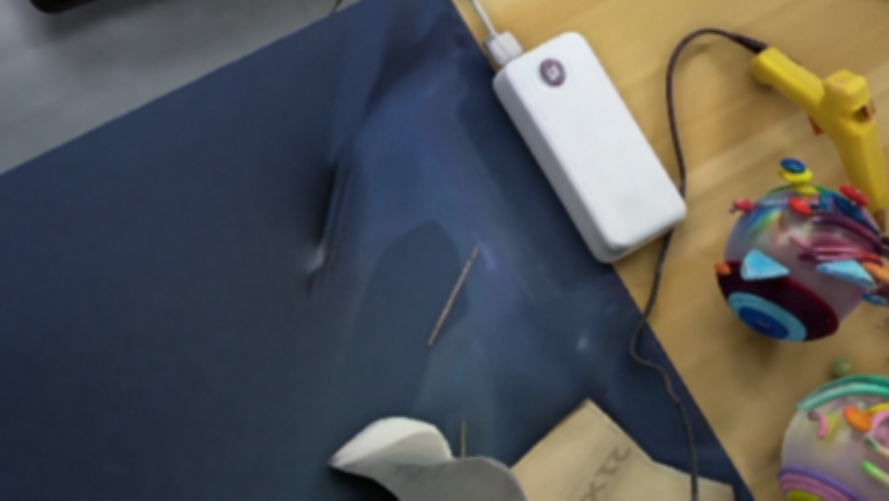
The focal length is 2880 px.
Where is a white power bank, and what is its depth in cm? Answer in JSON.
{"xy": [558, 111], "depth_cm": 194.4}
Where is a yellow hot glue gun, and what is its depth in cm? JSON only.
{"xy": [840, 105], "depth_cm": 194.4}
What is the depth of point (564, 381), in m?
1.907
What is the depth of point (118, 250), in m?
1.855
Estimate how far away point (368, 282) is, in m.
1.894
